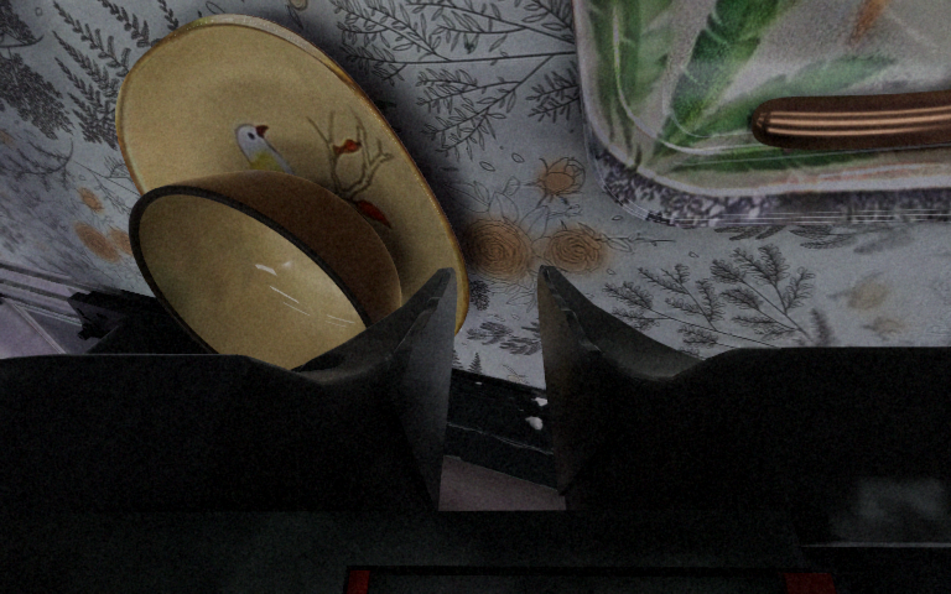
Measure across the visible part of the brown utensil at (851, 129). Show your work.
Real span ≈ 1.7 cm
Edge pixels: (850, 95), (853, 149)
Span in pixels = sqrt((853 - 850)^2 + (149 - 95)^2) = 54 px
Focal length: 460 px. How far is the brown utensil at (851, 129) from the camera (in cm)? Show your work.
Distance from the camera = focal length * real span / span in pixels = 460 * 1.7 / 54 = 14.5 cm
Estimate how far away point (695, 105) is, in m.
0.162
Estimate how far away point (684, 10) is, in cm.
14.5
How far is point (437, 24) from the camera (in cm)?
18.0
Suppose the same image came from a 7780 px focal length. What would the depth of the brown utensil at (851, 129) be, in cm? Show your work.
Distance from the camera = focal length * real span / span in pixels = 7780 * 1.7 / 54 = 244.9 cm
